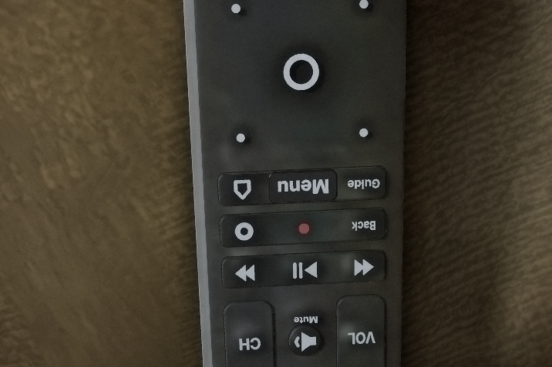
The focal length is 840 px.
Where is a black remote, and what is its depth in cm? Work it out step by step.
Location: (321, 324)
Edge pixels: (195, 217), (403, 217)
Size in the image = 403 - 195 = 208 px
True size ≈ 4.5 cm
Depth = focal length · true size / size in the image = 840 · 4.5 / 208 = 18.2 cm
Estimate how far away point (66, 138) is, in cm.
19.5
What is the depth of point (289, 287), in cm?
18.4
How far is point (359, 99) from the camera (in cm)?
17.4
